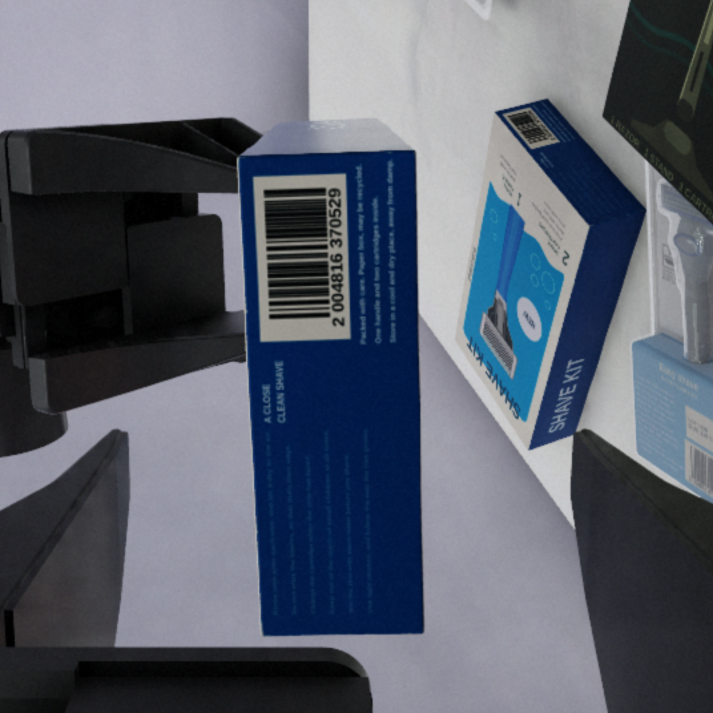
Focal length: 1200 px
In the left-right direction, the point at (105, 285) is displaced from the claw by 7.9 centimetres left.
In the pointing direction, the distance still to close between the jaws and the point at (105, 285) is 25.0 centimetres.
